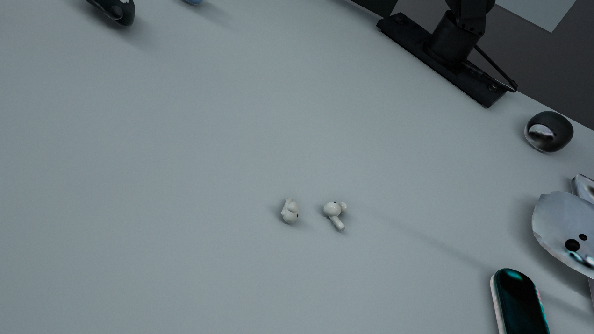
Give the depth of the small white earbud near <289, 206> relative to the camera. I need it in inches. Close to 20.0 inches.
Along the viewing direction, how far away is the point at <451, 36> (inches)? 32.3 inches, roughly.
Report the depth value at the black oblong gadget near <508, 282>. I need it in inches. The depth is 21.5 inches.
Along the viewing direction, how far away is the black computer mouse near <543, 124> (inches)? 31.1 inches, roughly.
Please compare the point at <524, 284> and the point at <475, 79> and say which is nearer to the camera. The point at <524, 284>, by the look of it.
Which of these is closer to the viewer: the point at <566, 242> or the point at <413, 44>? It looks like the point at <566, 242> is nearer.
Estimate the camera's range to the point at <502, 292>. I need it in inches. That's 21.0 inches.
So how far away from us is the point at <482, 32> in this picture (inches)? 31.5 inches from the camera.
